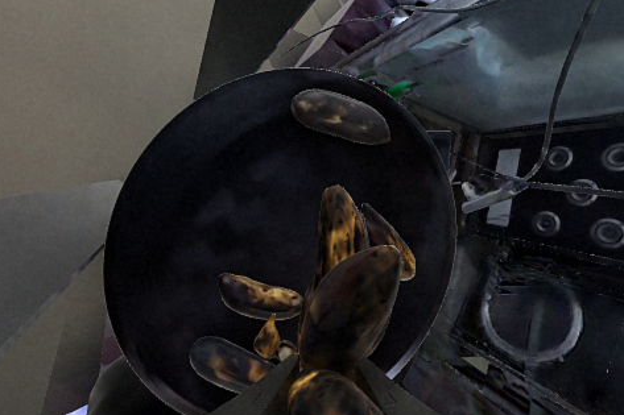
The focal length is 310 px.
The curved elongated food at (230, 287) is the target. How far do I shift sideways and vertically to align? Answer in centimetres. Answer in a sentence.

Translate 7.2cm to the left and 0.0cm up.

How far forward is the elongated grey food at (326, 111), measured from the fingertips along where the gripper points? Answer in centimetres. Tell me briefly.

The elongated grey food at (326, 111): 10.2cm.

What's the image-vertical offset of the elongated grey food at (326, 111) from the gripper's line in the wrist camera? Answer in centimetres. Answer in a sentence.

Go 13.0cm up.

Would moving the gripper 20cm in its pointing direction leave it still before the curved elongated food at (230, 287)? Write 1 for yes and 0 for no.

0

